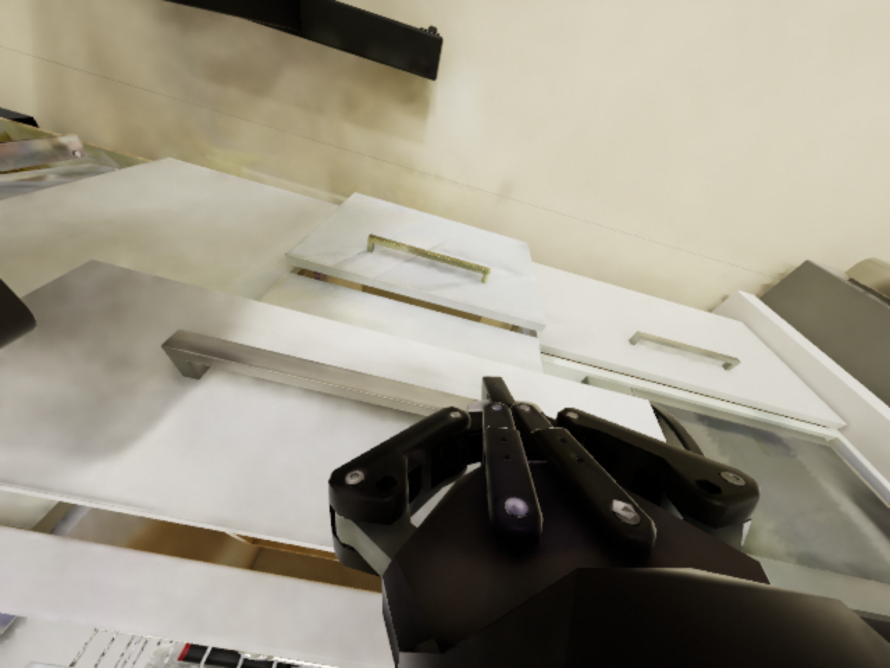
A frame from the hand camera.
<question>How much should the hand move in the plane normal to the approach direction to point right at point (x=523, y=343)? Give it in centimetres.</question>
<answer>11 cm right, then 6 cm down</answer>
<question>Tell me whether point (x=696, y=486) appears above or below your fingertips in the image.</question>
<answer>Below</answer>
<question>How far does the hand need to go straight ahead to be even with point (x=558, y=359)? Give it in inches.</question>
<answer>About 14 in</answer>
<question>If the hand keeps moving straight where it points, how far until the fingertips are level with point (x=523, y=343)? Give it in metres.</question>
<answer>About 0.33 m</answer>
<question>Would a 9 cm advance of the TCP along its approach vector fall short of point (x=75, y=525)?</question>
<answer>Nope</answer>
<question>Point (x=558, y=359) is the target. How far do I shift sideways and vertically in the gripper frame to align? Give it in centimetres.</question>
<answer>19 cm right, then 10 cm down</answer>
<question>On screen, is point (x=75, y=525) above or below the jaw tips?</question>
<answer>Below</answer>
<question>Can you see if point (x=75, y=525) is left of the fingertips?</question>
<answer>Yep</answer>
